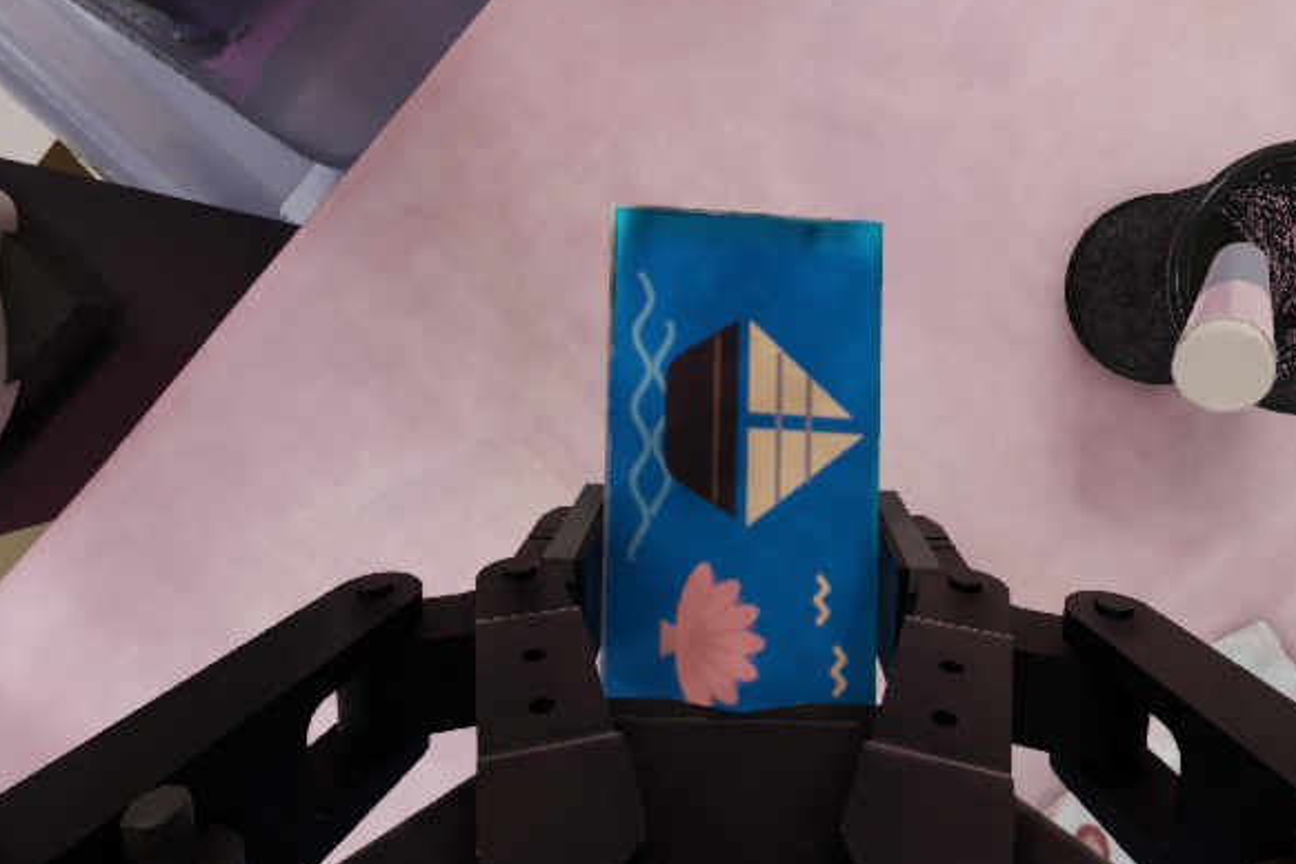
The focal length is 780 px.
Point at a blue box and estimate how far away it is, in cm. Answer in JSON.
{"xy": [719, 620], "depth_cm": 13.3}
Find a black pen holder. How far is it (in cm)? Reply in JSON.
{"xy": [1150, 252], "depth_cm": 28.4}
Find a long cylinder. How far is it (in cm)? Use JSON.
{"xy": [1241, 280], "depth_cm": 23.5}
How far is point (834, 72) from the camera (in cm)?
35.0
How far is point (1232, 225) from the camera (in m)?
0.341
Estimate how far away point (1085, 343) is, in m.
0.347
